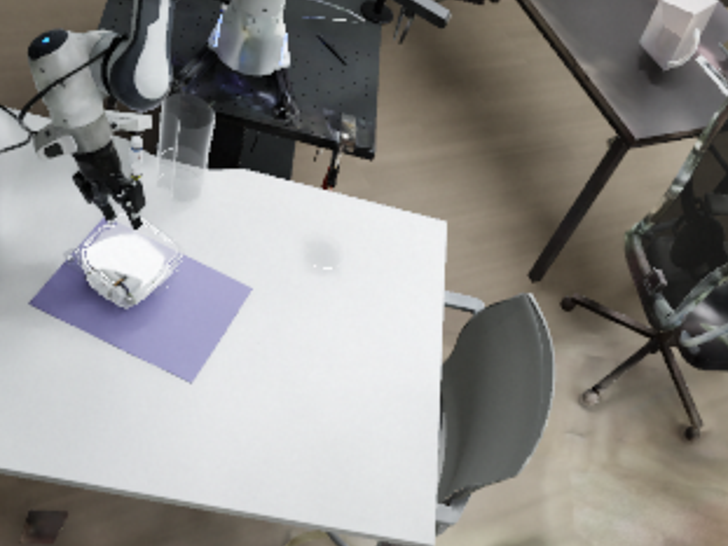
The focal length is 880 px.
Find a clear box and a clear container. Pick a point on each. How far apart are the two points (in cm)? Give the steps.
Clear box: pixel (122, 270), depth ≈ 160.7 cm
Clear container: pixel (179, 134), depth ≈ 167.8 cm
Offset in the image plane ≈ 28.2 cm
Depth offset = 167.8 - 160.7 = 7.1 cm
Straight-line distance = sqrt(offset in the image plane^2 + depth offset^2) = sqrt(28.2^2 + 7.1^2) = 29.1 cm
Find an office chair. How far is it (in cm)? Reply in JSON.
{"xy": [722, 258], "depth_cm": 229.8}
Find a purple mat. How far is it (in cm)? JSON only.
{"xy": [195, 317], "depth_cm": 169.1}
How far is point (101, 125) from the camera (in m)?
1.474
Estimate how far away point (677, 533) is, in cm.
269.4
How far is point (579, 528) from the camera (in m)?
2.598
